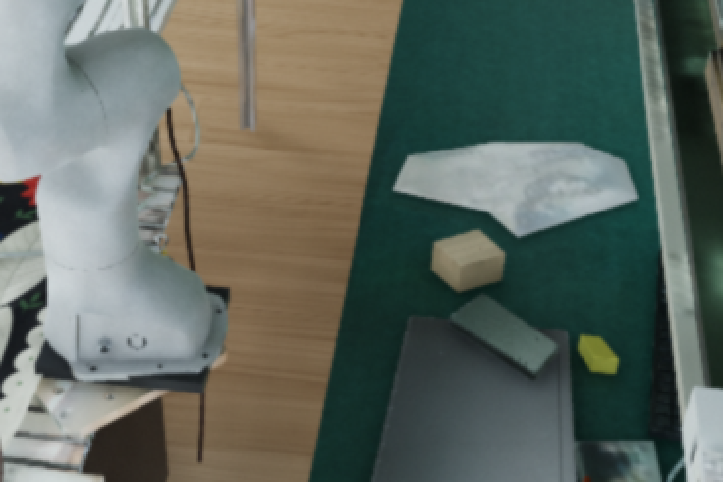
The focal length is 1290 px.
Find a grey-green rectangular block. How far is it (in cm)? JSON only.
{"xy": [501, 329], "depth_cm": 162.4}
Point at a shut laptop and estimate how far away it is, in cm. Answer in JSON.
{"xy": [456, 398], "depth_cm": 155.6}
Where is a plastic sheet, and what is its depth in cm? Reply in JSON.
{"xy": [458, 174], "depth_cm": 190.6}
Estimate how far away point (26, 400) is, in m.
1.516
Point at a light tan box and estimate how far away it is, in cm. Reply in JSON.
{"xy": [454, 254], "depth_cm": 171.5}
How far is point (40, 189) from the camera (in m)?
1.449
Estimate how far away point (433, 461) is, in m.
1.479
